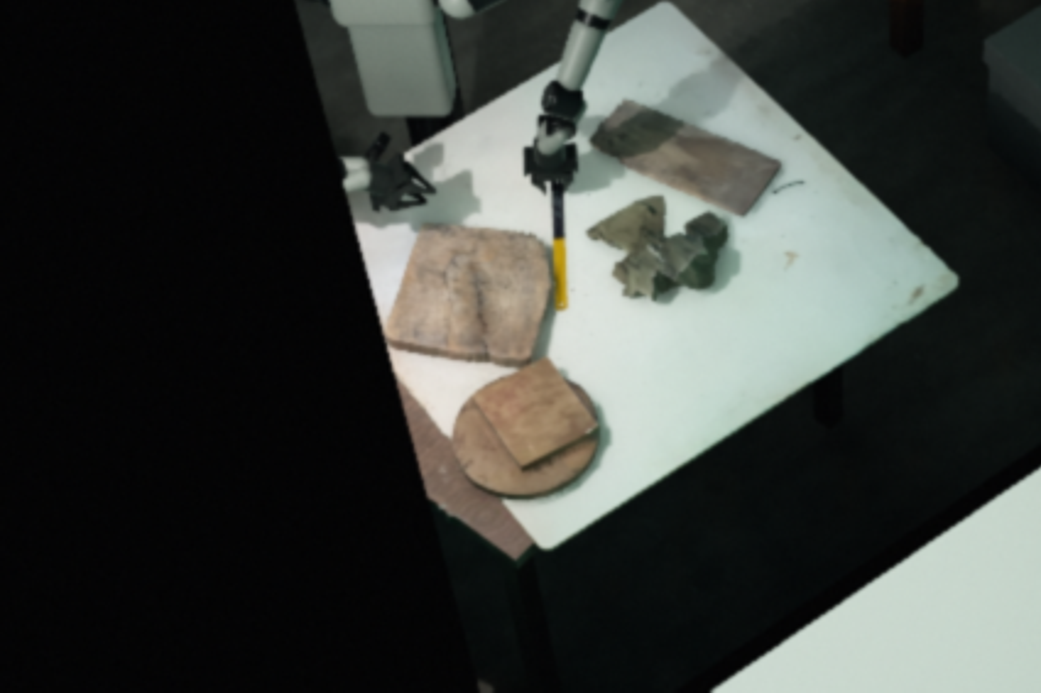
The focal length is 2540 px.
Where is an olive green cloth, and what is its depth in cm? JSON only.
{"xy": [655, 258], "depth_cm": 467.2}
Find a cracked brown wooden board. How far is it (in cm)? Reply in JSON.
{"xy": [449, 309], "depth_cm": 470.2}
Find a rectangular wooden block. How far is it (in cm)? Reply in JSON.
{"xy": [549, 422], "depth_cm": 452.0}
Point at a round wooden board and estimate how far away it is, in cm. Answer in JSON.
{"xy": [500, 478], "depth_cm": 447.9}
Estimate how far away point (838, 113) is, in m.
5.87
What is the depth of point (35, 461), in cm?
325.4
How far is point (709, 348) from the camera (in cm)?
463.8
